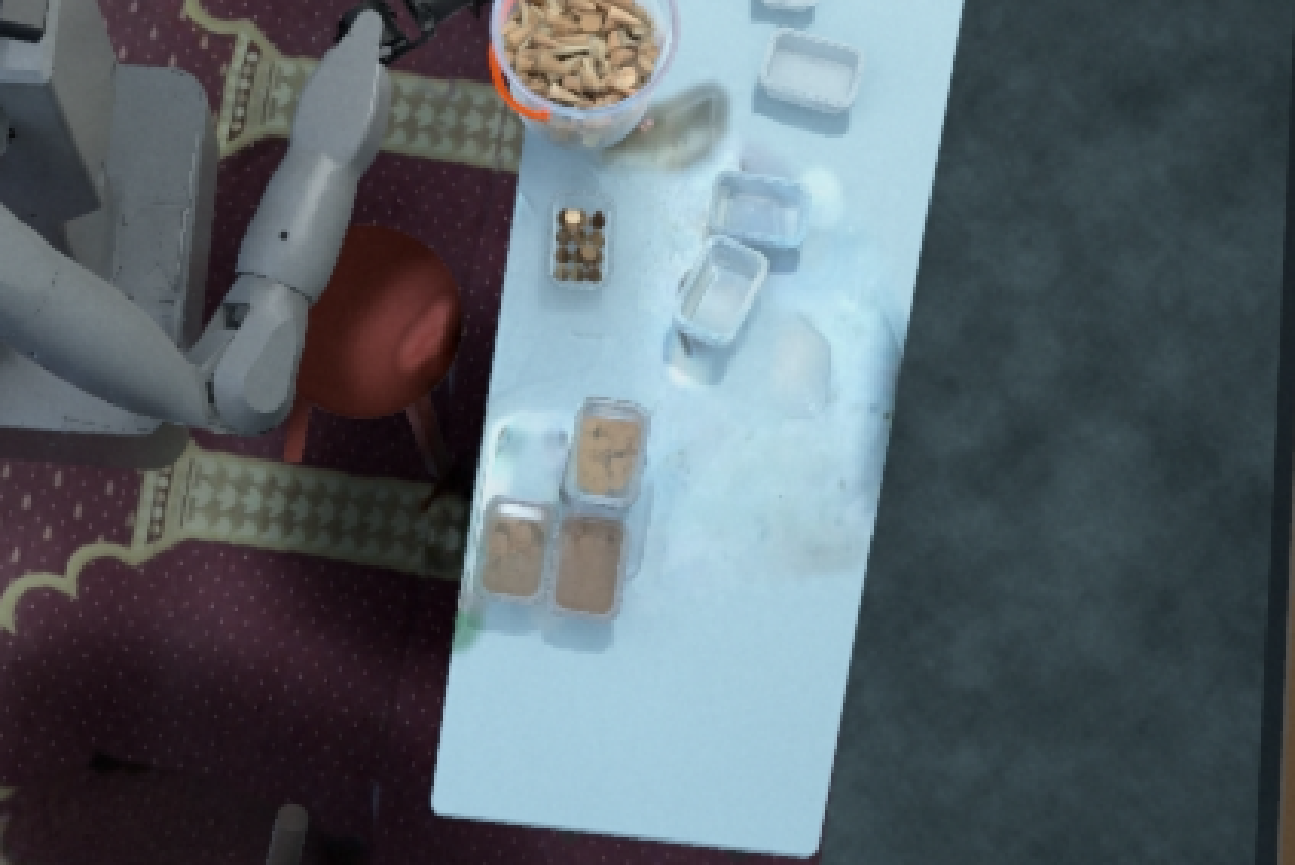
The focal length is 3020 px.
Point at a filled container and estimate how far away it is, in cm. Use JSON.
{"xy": [615, 423], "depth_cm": 325.7}
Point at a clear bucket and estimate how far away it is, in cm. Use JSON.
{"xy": [542, 114], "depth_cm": 325.6}
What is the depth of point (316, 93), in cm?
340.1
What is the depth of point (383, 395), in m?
3.730
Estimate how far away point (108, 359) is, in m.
3.219
